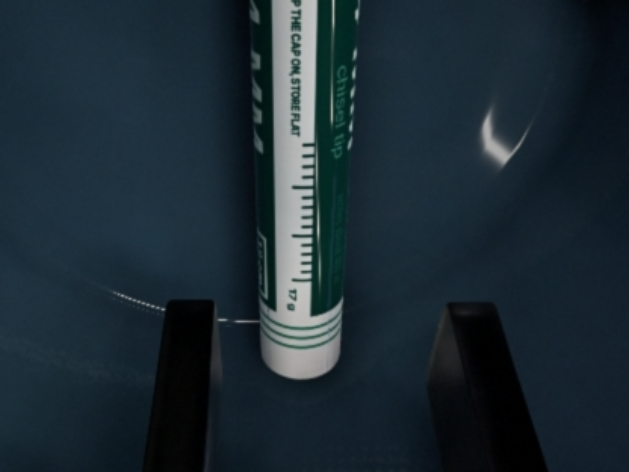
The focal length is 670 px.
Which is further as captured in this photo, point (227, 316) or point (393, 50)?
point (227, 316)

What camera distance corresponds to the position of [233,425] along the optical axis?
0.142 m

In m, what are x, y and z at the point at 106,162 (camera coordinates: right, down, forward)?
(-0.041, -0.015, 0.129)

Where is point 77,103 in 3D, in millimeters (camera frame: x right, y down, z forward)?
(-44, -25, 122)

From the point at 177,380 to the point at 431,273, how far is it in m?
0.081

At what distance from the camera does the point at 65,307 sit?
5.41 inches

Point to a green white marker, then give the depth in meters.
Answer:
[300, 257], 0.122 meters

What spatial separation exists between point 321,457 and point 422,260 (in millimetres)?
49

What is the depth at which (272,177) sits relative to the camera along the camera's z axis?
0.377 ft

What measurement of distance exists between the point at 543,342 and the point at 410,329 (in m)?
0.028

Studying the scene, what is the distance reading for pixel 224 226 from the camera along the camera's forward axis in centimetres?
14.2

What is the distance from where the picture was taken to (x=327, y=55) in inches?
4.03

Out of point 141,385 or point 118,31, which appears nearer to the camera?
point 118,31

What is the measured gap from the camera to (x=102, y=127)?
125mm

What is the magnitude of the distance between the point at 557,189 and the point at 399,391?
0.053 m

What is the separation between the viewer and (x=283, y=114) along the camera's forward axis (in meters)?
0.107

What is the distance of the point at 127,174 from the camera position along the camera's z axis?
132 millimetres
